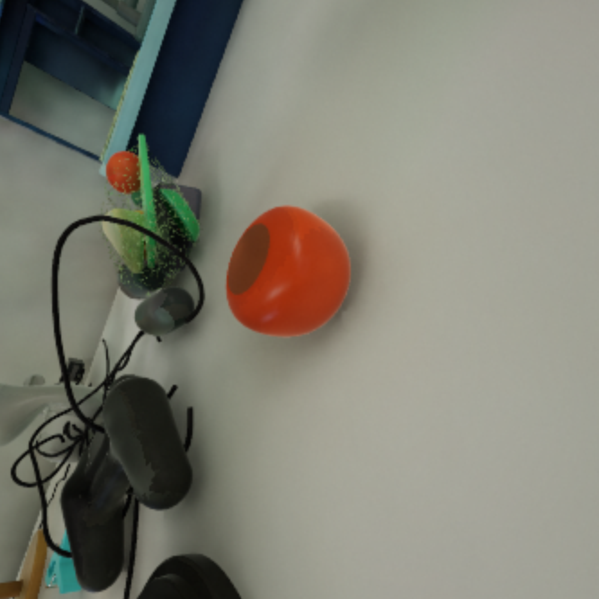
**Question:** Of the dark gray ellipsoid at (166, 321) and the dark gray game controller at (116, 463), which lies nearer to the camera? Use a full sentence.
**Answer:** Comparing the dark gray ellipsoid at (166, 321) with the dark gray game controller at (116, 463), the nearer to the camera is the dark gray game controller.

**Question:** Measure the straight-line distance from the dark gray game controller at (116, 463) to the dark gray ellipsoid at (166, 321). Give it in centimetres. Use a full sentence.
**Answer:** From the dark gray game controller at (116, 463) to the dark gray ellipsoid at (166, 321) it is 10.8 cm.

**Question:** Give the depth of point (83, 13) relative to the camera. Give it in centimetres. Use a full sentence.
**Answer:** The distance from the camera to point (83, 13) is 49.4 cm.

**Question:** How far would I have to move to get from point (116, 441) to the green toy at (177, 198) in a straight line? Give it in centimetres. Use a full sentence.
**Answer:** The Euclidean distance from point (116, 441) to the green toy at (177, 198) measures 19.6 cm.

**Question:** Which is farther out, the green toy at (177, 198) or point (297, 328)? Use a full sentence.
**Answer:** Seen from the camera, of the green toy at (177, 198) and point (297, 328) the further one is the green toy at (177, 198).

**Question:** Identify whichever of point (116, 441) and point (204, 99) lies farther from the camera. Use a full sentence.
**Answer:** Seen from the camera, of point (116, 441) and point (204, 99) the further one is point (204, 99).

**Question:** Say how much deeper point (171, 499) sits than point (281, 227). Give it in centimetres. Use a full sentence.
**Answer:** Point (171, 499) is more remote from the camera than point (281, 227) by 5.4 cm.

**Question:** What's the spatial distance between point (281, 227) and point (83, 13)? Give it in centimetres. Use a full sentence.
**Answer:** The estimated distance from point (83, 13) to point (281, 227) is 68.1 cm.

